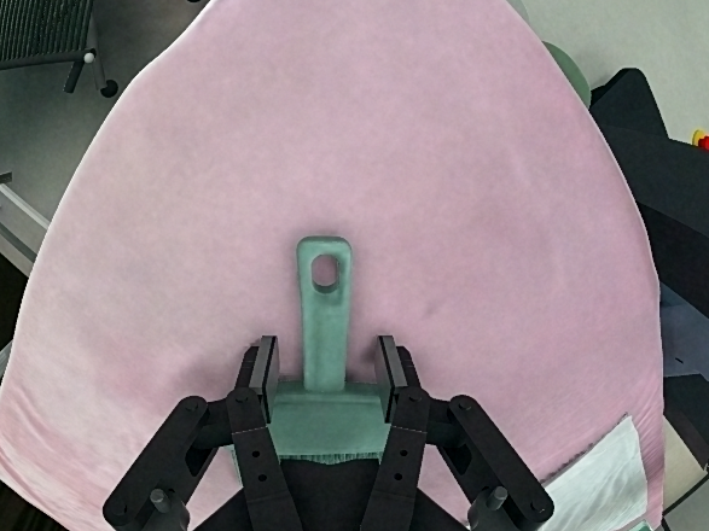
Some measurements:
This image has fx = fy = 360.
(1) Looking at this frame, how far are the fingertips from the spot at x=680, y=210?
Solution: 0.417 meters
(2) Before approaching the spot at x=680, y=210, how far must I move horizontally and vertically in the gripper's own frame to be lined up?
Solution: right: 0.393 meters; up: 0.061 meters
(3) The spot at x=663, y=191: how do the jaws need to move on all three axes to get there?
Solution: right: 0.406 meters; up: 0.073 meters; forward: 0.166 meters
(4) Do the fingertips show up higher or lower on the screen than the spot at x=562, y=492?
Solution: higher
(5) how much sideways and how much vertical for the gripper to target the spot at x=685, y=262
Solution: right: 0.424 meters; up: 0.003 meters
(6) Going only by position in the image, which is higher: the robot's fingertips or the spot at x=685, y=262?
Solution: the spot at x=685, y=262
